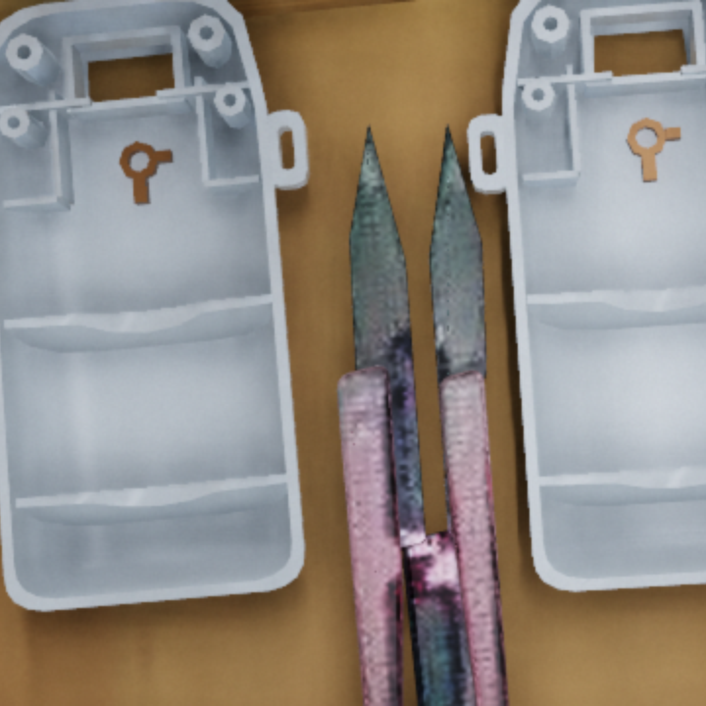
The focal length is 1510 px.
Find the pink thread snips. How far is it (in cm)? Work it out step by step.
Location: (463, 577)
Endpoints: (339, 421), (485, 412)
Size in the image = sqrt((485 - 339)^2 + (421 - 412)^2) = 146 px
Actual size: about 2.1 cm
Depth = focal length * actual size / size in the image = 1510 * 2.1 / 146 = 21.7 cm
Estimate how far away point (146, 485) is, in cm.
22.6
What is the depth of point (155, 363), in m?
0.228
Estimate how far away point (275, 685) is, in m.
0.224
